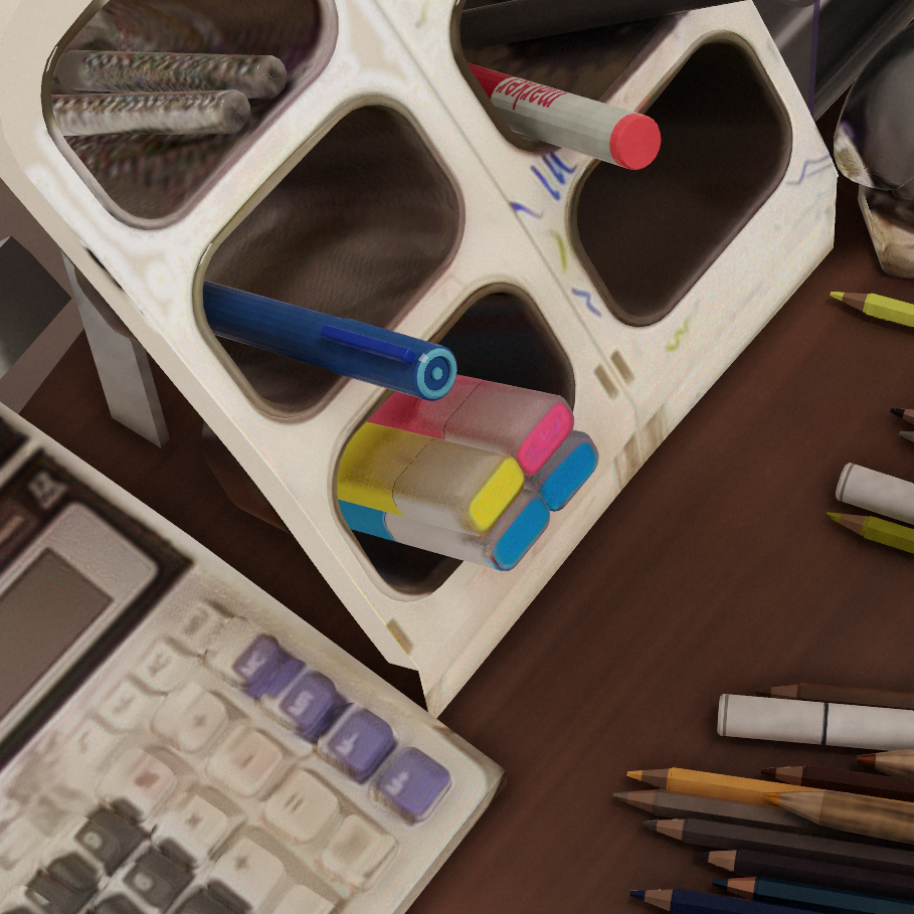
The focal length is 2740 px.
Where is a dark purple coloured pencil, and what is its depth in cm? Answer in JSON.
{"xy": [808, 868], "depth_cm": 71.8}
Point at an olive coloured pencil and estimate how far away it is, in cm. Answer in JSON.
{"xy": [872, 530], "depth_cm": 77.4}
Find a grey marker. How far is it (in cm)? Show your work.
Pixel: (528, 116)
Edge pixels: (552, 144), (567, 92)
Size in pixels = sqrt((567 - 552)^2 + (144 - 92)^2) = 54 px
True size: about 1.4 cm
Depth = focal length * true size / size in pixels = 2740 * 1.4 / 54 = 71.0 cm
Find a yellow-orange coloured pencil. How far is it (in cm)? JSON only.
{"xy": [720, 786], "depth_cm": 73.3}
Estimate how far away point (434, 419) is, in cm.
74.3
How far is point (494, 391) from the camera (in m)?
0.740
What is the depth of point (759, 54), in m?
0.784
